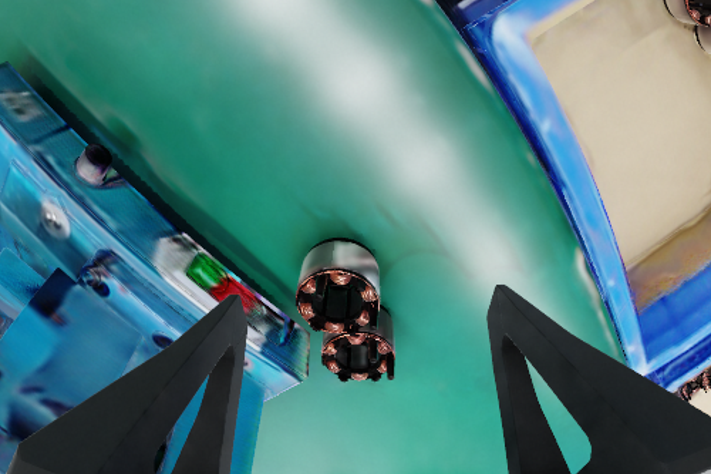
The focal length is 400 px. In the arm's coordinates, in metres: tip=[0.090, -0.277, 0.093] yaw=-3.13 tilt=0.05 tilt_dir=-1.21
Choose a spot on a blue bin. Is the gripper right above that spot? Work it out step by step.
Blue bin: at (583, 209)
Where the gripper would land: (367, 156)
Error right in the image ≈ 0.135 m
Error up in the image ≈ -0.026 m
Image right, in the arm's axes = (cos(yaw), sin(yaw)) = (cos(-3.13), sin(-3.13)) = (-1.000, -0.012)
Image up, in the arm's axes = (-sin(yaw), cos(yaw)) = (0.012, -1.000)
Move = error right · image right + error up · image up = 0.135 · (-1.000, -0.012) + (-0.026) · (0.012, -1.000) = (-0.135, 0.024) m
Goal = tip + move = (0.090, -0.277) + (-0.135, 0.024) = (-0.045, -0.253) m
Distance to move = √((-0.135)² + 0.024²) = 0.137 m
Lined up (within 0.02 m)? 0.137 ≥ 0.02, so no
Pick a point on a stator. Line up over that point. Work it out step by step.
Stator: at (353, 360)
Where the gripper would land: (367, 156)
Error right in the image ≈ -0.009 m
Error up in the image ≈ -0.138 m
Image right, in the arm's axes = (cos(yaw), sin(yaw)) = (cos(-3.13), sin(-3.13)) = (-1.000, -0.012)
Image up, in the arm's axes = (-sin(yaw), cos(yaw)) = (0.012, -1.000)
Move = error right · image right + error up · image up = -0.009 · (-1.000, -0.012) + (-0.138) · (0.012, -1.000) = (0.007, 0.138) m
Goal = tip + move = (0.090, -0.277) + (0.007, 0.138) = (0.097, -0.139) m
Distance to move = √(0.007² + 0.138²) = 0.138 m
Lined up before moving (within 0.02 m)? 0.138 ≥ 0.02, so no
